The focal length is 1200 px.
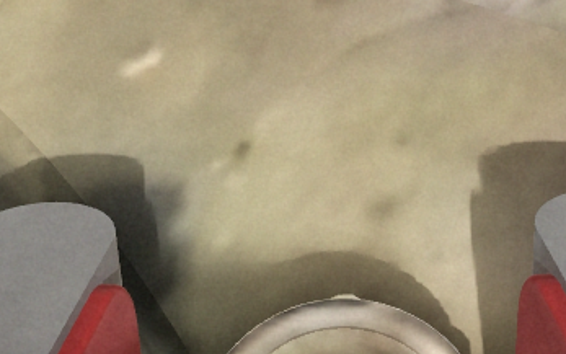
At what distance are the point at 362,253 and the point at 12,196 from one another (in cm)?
6.6

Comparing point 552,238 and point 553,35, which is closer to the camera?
point 552,238

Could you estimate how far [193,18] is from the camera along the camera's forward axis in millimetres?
201

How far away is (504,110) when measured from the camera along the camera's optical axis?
0.632 feet

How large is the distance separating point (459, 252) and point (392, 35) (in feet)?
0.127

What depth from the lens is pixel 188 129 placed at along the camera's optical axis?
0.194 meters

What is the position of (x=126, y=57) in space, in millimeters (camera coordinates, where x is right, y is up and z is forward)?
(-26, 20, 199)

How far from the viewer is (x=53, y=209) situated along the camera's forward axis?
0.155 m

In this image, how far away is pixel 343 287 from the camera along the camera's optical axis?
183 millimetres

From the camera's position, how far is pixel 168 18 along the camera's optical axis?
7.93 inches

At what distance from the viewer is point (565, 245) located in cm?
14.1

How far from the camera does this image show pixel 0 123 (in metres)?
0.197

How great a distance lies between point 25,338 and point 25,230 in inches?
0.96

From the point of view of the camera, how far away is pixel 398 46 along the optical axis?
198 millimetres

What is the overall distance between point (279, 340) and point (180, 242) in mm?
35

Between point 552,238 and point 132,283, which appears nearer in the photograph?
point 552,238

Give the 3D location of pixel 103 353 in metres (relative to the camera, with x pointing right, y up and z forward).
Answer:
(-0.020, -0.020, 0.137)

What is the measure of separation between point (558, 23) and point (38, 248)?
0.096 meters

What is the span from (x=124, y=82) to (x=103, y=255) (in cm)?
5.9

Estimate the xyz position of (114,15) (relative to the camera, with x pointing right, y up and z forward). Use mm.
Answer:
(-28, 27, 202)
